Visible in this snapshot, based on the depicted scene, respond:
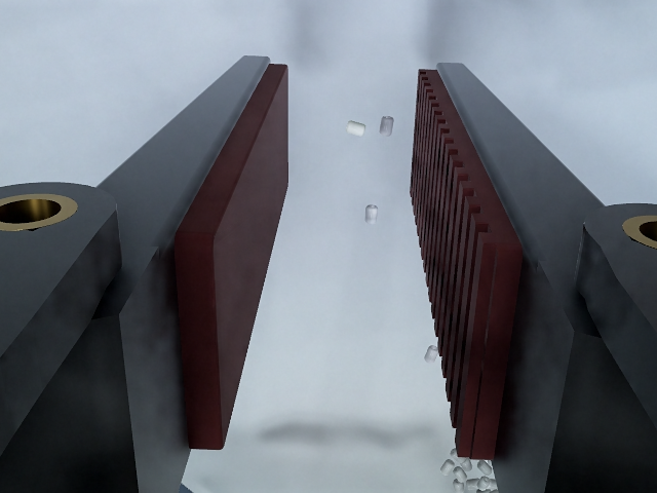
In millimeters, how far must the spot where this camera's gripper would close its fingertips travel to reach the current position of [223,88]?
29

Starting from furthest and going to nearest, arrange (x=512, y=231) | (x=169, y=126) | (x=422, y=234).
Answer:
(x=422, y=234), (x=169, y=126), (x=512, y=231)

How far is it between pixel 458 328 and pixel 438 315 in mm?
14

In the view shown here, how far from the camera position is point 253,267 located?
0.083 m

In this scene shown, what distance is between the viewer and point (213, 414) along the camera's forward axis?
0.064m

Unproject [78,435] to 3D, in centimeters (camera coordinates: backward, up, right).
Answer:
(-4.7, -1.2, -1.6)

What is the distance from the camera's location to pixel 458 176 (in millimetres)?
73

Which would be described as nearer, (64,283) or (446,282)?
(64,283)

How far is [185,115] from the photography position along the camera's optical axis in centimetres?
8.6

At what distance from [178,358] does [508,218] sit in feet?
0.098

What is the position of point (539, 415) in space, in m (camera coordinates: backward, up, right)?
(-0.051, -0.012, 0.015)

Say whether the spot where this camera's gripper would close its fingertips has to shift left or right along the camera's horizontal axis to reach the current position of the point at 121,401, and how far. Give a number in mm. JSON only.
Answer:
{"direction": "left", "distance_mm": 17}

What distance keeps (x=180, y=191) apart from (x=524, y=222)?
2.9 cm

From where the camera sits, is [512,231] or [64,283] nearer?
[64,283]

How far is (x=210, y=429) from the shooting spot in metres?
0.065

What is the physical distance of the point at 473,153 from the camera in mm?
79

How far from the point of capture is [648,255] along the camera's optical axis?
0.140ft

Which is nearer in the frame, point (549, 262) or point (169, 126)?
point (549, 262)

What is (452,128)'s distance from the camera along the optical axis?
0.087 metres

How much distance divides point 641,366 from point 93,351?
3.1cm

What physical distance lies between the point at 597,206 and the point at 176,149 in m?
0.040

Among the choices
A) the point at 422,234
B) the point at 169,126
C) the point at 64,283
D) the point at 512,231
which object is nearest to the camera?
the point at 64,283

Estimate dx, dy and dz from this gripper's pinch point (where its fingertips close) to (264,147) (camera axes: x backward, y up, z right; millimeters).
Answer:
(32, -7, -12)

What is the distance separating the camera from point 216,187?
0.222ft

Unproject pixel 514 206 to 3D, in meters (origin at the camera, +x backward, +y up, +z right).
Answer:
(-0.063, 0.003, 0.016)
